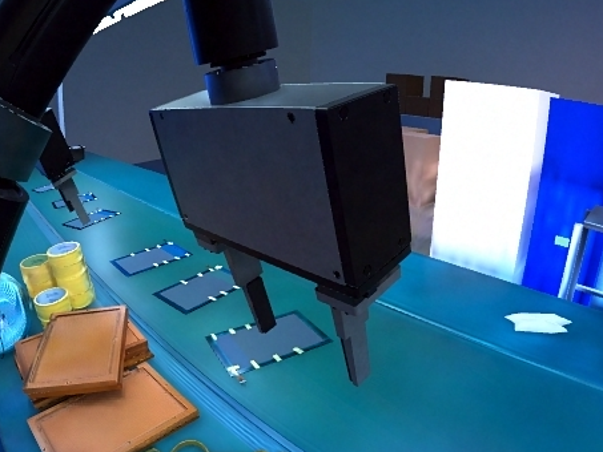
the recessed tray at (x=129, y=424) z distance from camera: 0.568 metres.
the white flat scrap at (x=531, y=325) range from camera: 0.796 metres.
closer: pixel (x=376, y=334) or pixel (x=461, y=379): Pixel (x=461, y=379).
